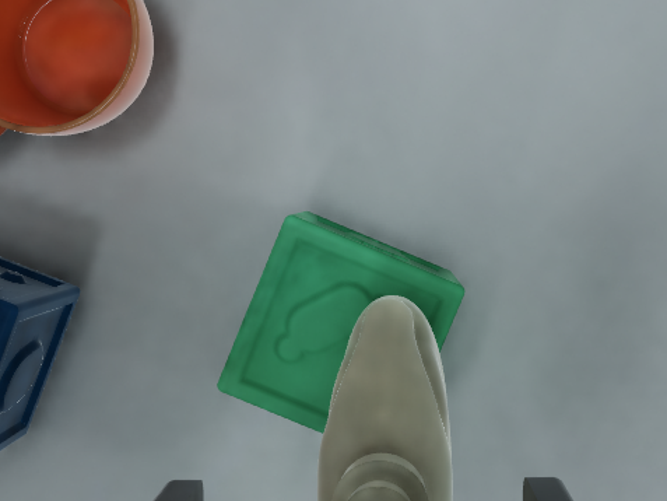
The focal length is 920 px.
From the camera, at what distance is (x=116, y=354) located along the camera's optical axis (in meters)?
0.314

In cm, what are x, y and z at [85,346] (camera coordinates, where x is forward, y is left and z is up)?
(31.4, 8.2, -3.2)

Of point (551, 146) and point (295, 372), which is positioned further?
point (551, 146)

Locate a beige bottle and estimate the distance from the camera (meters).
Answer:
(410, 489), 0.170 meters

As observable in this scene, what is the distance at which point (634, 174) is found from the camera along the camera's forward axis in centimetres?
30.0

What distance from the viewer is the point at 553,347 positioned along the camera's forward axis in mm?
305

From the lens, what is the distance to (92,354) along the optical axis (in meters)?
0.314

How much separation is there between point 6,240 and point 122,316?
0.151 feet

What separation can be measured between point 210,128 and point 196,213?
0.094 ft

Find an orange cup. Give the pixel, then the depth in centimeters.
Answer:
[39,46], 30.5 centimeters

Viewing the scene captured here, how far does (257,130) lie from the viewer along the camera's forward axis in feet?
1.004

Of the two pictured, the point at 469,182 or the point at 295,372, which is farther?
the point at 469,182

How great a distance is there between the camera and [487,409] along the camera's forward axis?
0.307m

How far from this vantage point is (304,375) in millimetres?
258

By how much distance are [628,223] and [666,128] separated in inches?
1.32

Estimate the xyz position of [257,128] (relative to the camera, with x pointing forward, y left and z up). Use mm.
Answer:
(306, 25, 40)

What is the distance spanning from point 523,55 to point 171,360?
155 millimetres

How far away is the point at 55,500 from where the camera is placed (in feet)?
1.043
